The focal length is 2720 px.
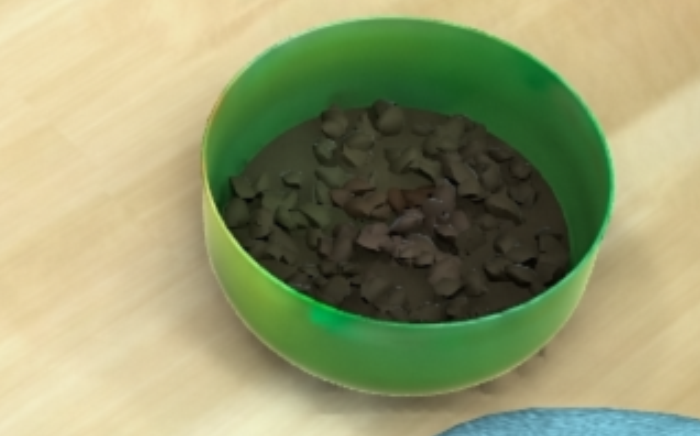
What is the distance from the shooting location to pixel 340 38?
821mm

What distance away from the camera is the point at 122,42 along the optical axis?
0.867 metres

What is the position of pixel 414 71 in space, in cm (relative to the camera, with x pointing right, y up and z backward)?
(2.0, 4.5, -83.5)

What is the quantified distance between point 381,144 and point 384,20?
38 millimetres

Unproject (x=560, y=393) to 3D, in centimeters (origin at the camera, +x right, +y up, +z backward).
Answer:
(6.1, -5.1, -79.0)

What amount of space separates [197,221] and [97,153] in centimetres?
4.0

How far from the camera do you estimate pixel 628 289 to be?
0.818 m

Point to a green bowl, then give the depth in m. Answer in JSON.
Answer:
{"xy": [329, 351], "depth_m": 0.760}

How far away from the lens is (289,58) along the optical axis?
2.677 ft

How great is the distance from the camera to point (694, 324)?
81.1 centimetres

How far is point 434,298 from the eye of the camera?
0.791 meters

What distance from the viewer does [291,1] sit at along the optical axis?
88.5 centimetres

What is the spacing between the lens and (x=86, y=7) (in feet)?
2.875

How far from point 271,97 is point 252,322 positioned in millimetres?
81

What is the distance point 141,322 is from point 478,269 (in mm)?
100
